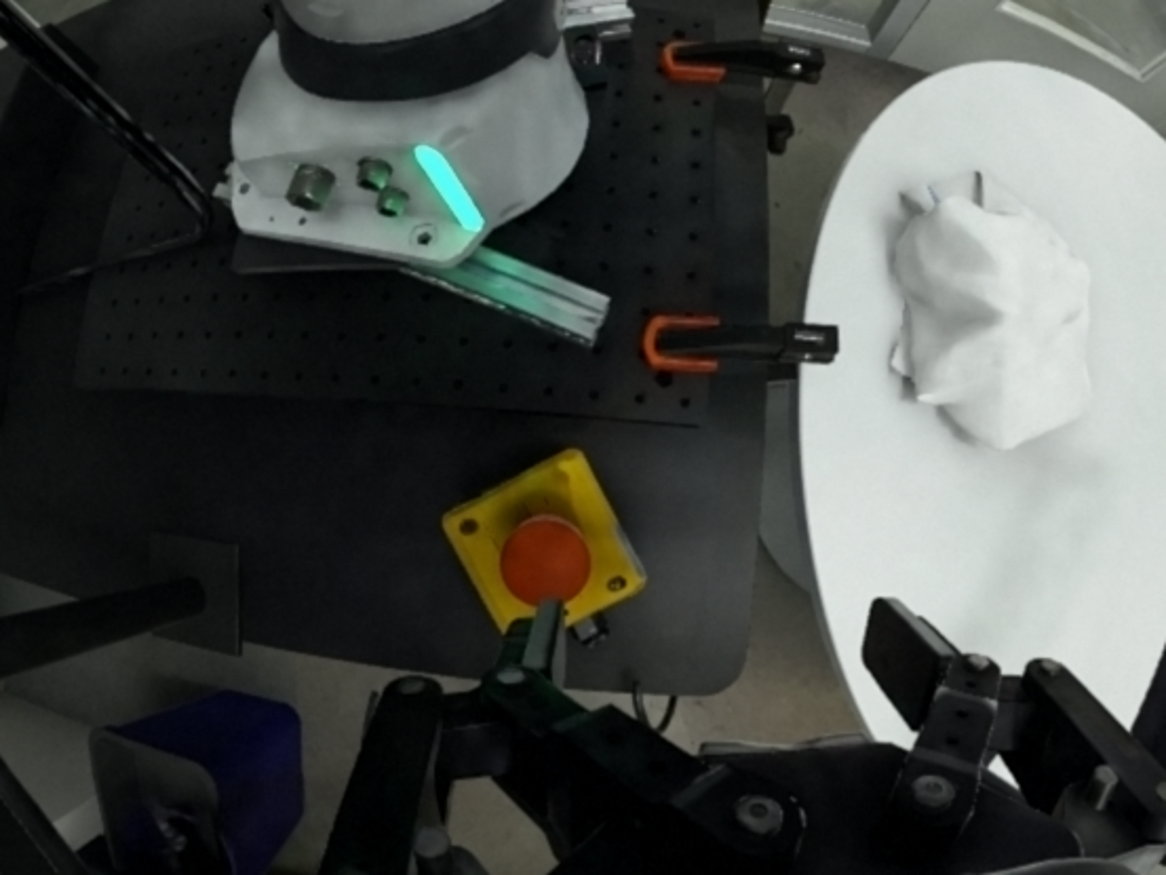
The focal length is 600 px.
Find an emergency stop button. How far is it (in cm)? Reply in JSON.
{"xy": [523, 553], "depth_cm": 23.1}
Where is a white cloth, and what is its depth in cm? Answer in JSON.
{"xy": [1021, 285], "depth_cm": 34.3}
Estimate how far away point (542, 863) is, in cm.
107.8
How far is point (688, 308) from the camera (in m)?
0.33
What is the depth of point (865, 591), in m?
0.42
